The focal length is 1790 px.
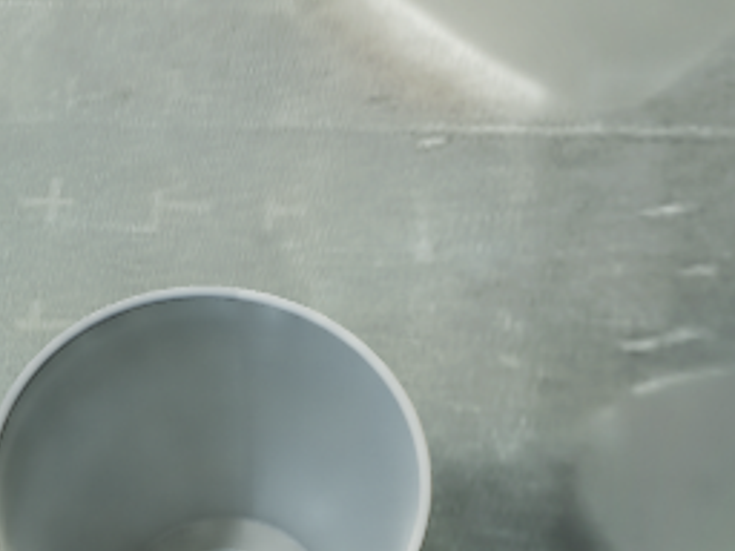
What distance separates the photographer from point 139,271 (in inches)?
25.55

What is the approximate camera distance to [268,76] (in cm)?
69.5

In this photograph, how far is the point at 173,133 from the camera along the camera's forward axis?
681mm

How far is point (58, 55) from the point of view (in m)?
0.699

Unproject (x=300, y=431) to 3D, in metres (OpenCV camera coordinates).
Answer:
(-0.021, 0.049, 0.563)

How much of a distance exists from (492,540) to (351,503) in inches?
2.31

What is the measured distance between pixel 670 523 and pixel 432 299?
11.5 cm

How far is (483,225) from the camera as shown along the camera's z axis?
2.170 feet

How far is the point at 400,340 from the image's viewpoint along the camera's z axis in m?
0.636

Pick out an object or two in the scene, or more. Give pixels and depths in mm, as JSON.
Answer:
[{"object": "round open container", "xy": [99, 446], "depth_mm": 553}]

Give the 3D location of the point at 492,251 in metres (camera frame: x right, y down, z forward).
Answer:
(0.045, -0.008, 0.656)

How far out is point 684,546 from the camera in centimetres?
59.8

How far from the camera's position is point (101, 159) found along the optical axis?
0.674m
